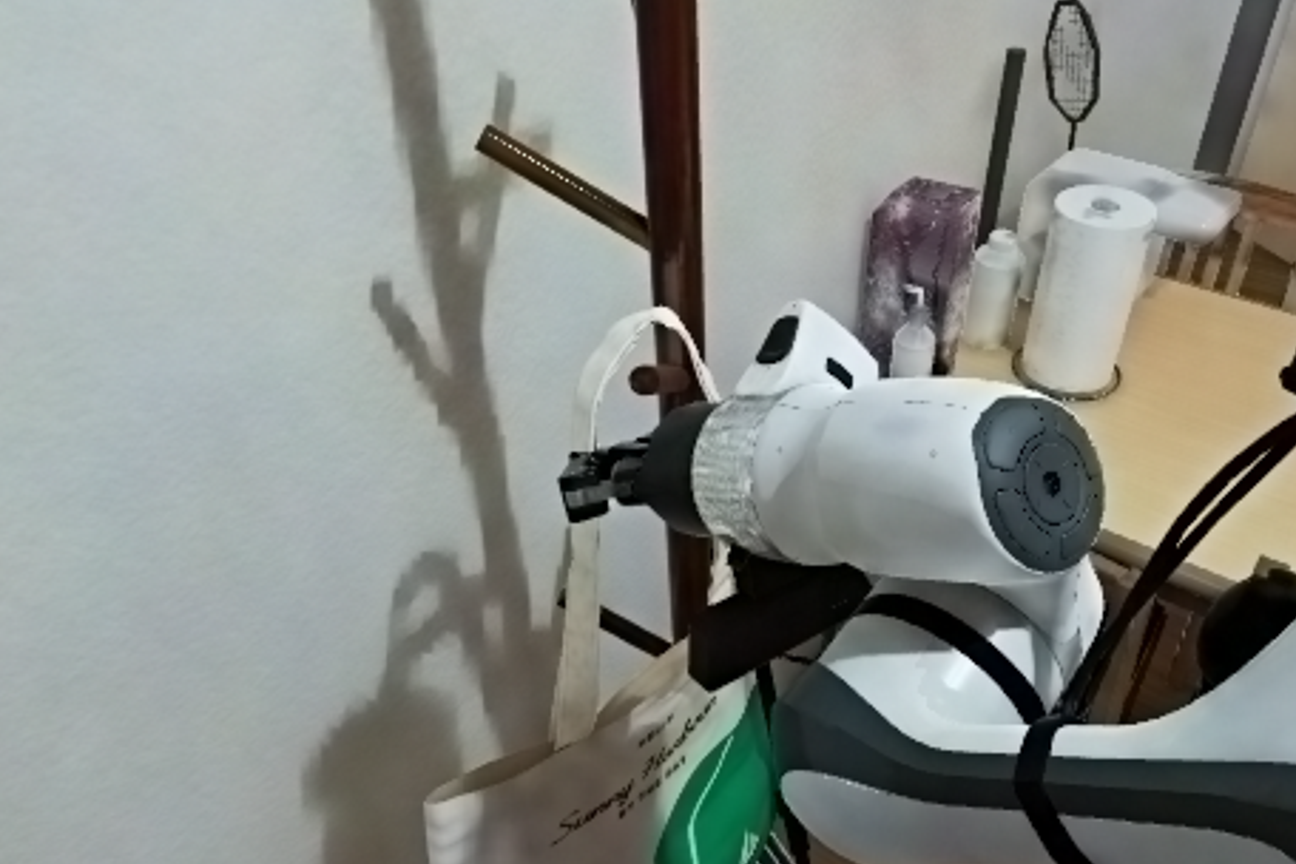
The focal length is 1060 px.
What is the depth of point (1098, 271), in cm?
150.0
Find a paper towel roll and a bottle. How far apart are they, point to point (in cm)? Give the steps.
Paper towel roll: pixel (1092, 245), depth ~ 148.0 cm
Bottle: pixel (1004, 257), depth ~ 164.6 cm
Gap across the image ~ 7.7 cm
Depth gap = 164.6 - 148.0 = 16.6 cm
Total distance = sqrt(gap across the image**2 + depth gap**2) = sqrt(7.7**2 + 16.6**2) = 18.3 cm
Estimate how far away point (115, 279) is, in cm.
64.5
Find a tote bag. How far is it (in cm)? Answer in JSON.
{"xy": [538, 837], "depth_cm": 77.8}
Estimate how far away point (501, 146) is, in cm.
66.2
